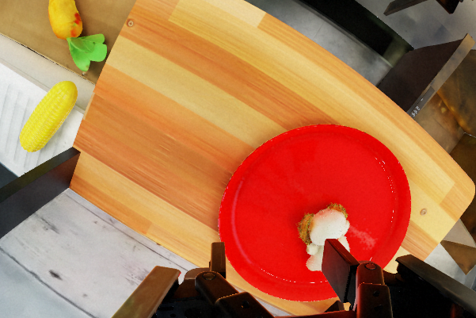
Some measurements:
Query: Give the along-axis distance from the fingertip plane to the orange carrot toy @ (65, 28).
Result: 15.5 cm
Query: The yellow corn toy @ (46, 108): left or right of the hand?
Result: left
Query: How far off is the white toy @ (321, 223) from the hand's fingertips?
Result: 8.0 cm
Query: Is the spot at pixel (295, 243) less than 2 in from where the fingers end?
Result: no
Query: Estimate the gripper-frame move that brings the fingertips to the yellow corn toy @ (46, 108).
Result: 19.1 cm left; 9.3 cm up; 8.3 cm forward
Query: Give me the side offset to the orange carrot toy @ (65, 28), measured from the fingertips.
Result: 21.5 cm left
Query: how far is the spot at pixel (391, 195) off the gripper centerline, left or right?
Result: 13.2 cm right
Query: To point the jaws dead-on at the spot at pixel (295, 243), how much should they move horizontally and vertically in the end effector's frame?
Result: 4.3 cm right; 4.0 cm down
